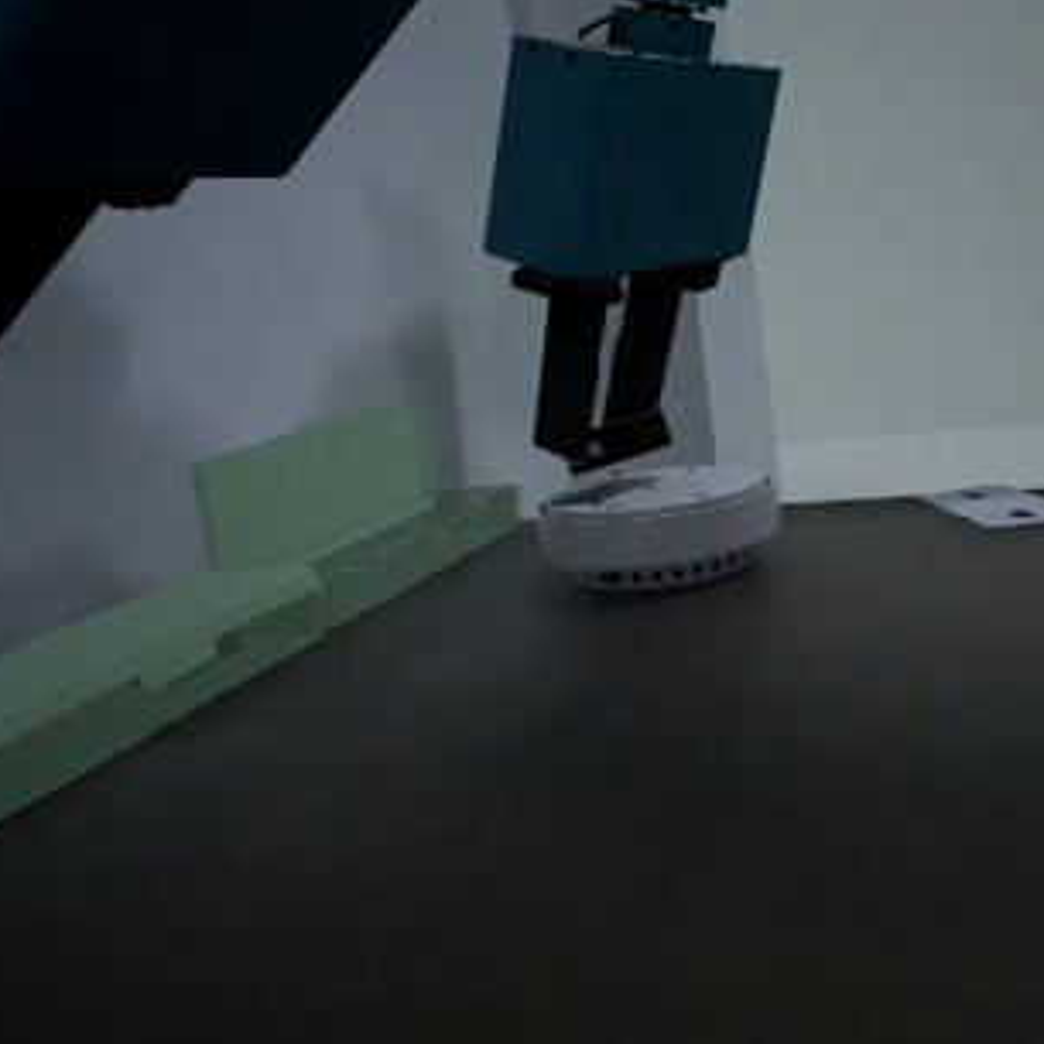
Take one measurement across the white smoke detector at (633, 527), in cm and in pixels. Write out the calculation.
Physical size ≈ 9.9 cm
Edges: (537, 527), (780, 527)
Apparent size = 780 - 537 = 243 px
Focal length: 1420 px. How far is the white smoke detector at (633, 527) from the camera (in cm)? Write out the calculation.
Depth = focal length * physical size / apparent size = 1420 * 9.9 / 243 = 57.9 cm
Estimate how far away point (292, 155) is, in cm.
40.9
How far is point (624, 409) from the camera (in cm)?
63.0
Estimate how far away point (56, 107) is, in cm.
30.5
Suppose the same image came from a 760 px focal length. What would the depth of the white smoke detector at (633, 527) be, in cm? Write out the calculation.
Depth = focal length * physical size / apparent size = 760 * 9.9 / 243 = 31.0 cm
